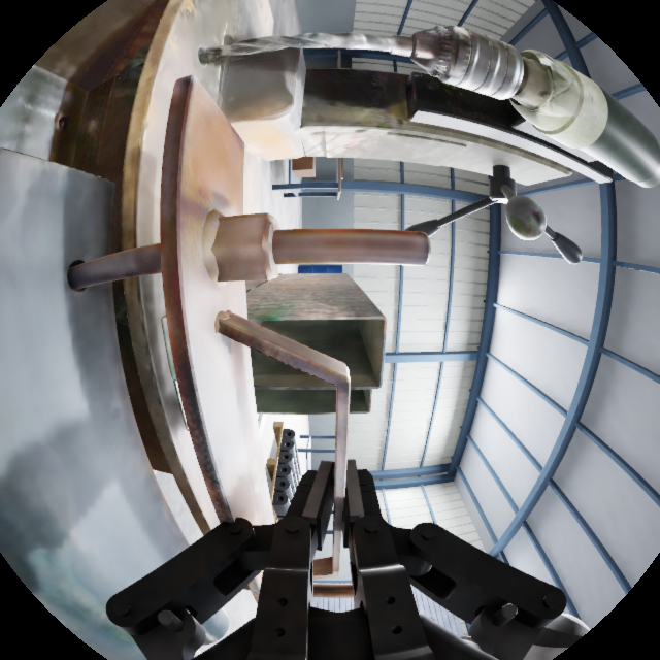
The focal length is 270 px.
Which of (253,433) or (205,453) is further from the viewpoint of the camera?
(253,433)

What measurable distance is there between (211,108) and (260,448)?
13.5cm

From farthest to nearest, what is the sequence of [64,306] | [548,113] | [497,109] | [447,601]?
1. [497,109]
2. [548,113]
3. [64,306]
4. [447,601]

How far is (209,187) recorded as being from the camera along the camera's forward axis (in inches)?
2.60

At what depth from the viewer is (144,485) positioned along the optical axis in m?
0.116

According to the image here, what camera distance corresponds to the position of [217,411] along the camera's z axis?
0.072 meters

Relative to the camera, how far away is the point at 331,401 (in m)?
0.194

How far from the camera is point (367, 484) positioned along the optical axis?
3.98 inches

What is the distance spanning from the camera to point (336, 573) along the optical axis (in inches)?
4.06

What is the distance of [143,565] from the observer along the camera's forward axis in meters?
0.090

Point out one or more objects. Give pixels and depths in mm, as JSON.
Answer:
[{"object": "rusty metal bracket", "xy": [201, 195], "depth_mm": 62}, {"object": "drill press", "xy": [489, 131], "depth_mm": 186}]

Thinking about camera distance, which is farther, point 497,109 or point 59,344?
point 497,109

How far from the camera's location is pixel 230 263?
7.0 cm

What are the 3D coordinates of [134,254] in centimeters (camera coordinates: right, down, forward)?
(-6.6, -2.6, 7.4)

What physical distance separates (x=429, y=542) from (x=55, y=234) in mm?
173

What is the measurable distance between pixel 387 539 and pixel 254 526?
0.150 feet

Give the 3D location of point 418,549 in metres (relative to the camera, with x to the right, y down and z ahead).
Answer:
(0.027, 0.068, 0.062)

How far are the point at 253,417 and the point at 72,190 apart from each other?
0.129 meters
